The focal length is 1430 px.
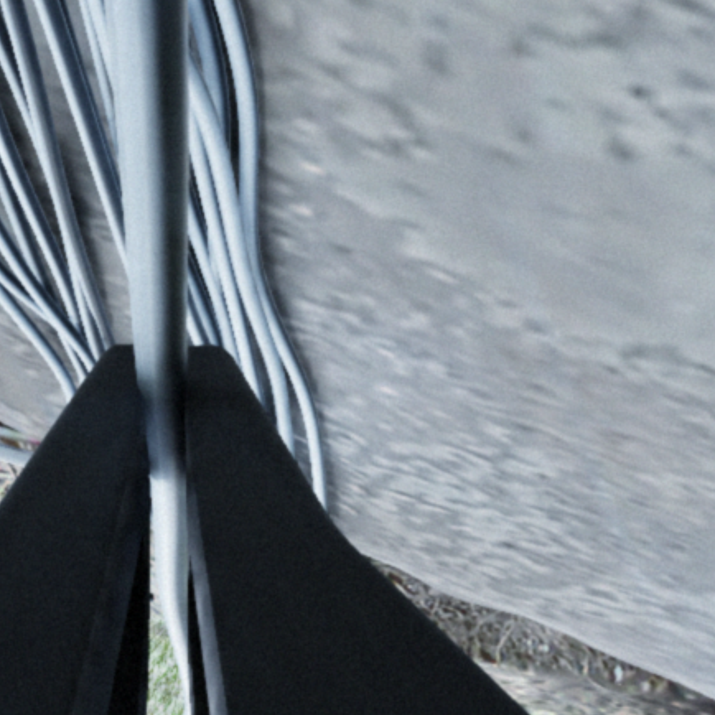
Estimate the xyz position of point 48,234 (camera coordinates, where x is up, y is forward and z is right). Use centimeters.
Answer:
(2.6, 30.0, -6.5)

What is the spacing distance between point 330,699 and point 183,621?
12.9cm

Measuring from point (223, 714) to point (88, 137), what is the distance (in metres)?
0.178

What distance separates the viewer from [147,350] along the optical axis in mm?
91

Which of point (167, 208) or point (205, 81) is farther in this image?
point (205, 81)

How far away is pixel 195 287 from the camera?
0.973 ft

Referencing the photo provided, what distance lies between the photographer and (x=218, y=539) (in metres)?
0.079

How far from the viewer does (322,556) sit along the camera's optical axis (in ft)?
0.254

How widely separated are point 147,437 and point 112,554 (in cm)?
3.1

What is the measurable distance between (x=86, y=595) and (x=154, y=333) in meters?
0.021

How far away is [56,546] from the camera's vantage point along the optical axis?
77 millimetres

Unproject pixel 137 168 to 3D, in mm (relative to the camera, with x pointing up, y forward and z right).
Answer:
(9, 69, -11)

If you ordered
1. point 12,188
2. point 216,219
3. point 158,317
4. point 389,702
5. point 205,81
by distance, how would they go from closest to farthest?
1. point 389,702
2. point 158,317
3. point 205,81
4. point 216,219
5. point 12,188

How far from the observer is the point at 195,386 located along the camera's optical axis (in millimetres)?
101

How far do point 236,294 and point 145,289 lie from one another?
205 millimetres

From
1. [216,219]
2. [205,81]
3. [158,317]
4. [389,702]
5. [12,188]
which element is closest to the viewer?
[389,702]

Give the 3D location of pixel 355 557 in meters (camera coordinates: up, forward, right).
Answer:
(-0.011, 0.077, 0.000)

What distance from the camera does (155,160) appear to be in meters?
0.068

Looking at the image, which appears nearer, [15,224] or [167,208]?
[167,208]

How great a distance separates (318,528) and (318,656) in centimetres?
1.4

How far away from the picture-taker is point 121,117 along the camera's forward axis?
6.6 centimetres

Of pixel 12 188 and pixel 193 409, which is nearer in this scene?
pixel 193 409

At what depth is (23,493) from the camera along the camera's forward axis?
0.083 m
